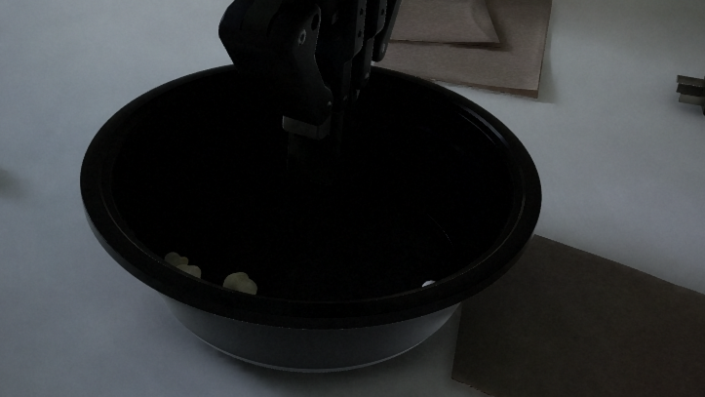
larger camera distance the point at (277, 300) or the point at (293, 131) = The point at (293, 131).
larger camera distance the point at (116, 214) or the point at (336, 209) = The point at (336, 209).
larger camera distance the point at (557, 91) or the point at (399, 224) = The point at (557, 91).
the point at (491, 92) z distance from camera = 52.2 cm.
the point at (336, 209) → the point at (277, 300) length = 13.2 cm.
straight-line distance the point at (399, 224) to the point at (116, 214) = 13.7 cm.
